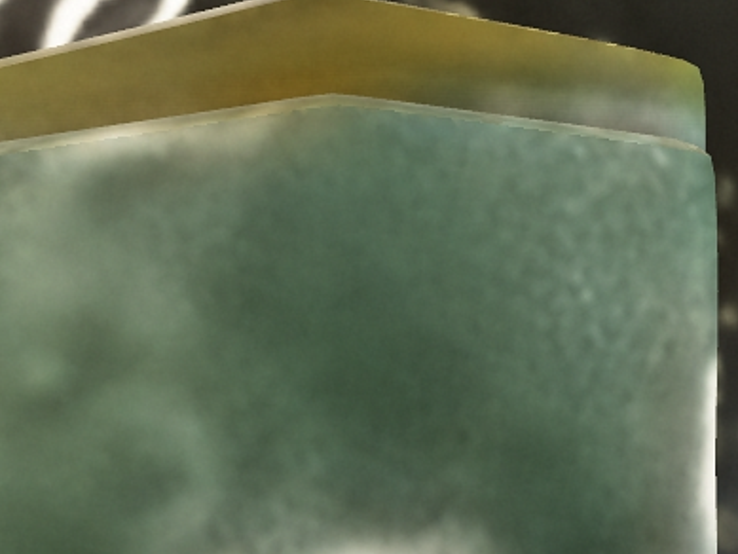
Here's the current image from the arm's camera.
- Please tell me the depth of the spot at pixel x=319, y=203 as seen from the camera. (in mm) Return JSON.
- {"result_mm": 86}
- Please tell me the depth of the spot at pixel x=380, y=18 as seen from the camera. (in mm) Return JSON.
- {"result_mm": 94}
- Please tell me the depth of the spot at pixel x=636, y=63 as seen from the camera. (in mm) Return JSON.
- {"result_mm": 99}
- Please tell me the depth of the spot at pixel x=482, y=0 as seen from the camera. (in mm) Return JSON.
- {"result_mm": 164}
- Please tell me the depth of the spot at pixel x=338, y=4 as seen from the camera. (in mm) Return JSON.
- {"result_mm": 94}
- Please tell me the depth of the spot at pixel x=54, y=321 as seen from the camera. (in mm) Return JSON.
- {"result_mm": 82}
